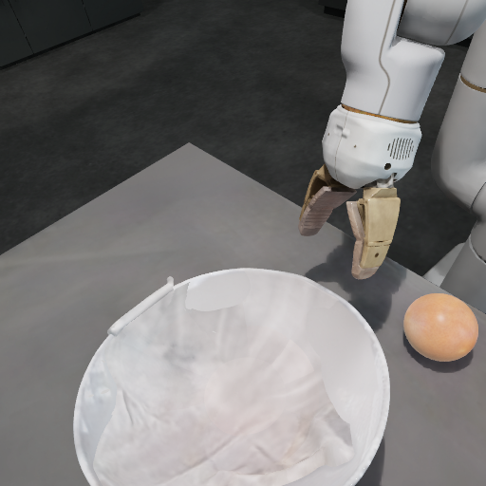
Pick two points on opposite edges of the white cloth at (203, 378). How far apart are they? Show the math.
Real size ≈ 24.4 cm
Opposite edges: (113, 378), (322, 378)
Size in pixels = 322 − 113 = 209 px
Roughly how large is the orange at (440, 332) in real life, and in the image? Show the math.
Real size ≈ 8.3 cm
Opposite edges: (440, 293), (440, 361)
Size in pixels = 361 − 293 = 68 px
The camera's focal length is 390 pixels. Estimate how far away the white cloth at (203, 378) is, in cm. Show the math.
Distance = focal length × real size / size in pixels = 390 × 24.4 / 209 = 45.5 cm
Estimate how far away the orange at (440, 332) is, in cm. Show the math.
Distance = focal length × real size / size in pixels = 390 × 8.3 / 68 = 47.6 cm
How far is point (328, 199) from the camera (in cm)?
46.6
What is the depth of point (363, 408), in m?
0.381
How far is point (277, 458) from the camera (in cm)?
41.4
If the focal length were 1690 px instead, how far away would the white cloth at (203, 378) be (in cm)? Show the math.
Distance = focal length × real size / size in pixels = 1690 × 24.4 / 209 = 197.3 cm
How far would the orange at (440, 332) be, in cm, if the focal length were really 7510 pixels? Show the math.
Distance = focal length × real size / size in pixels = 7510 × 8.3 / 68 = 916.7 cm
